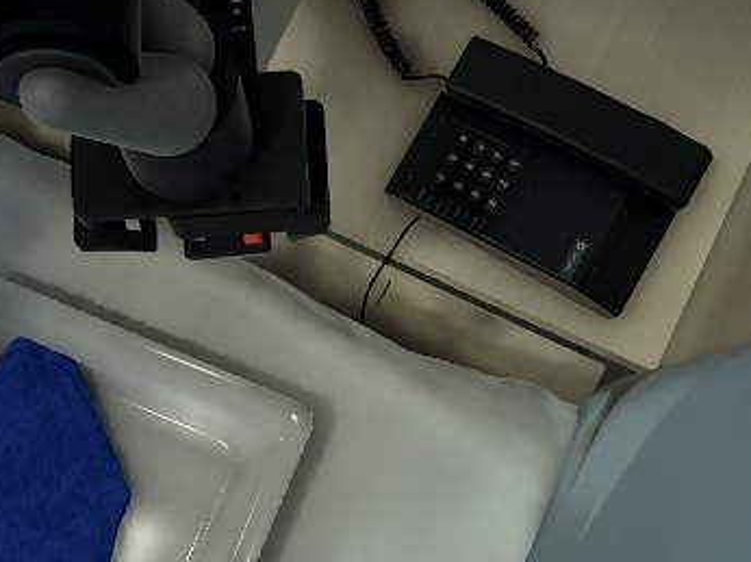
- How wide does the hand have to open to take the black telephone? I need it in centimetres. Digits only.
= 4.8
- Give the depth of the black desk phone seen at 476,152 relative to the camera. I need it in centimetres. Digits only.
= 79.1
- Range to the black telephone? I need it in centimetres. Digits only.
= 78.2
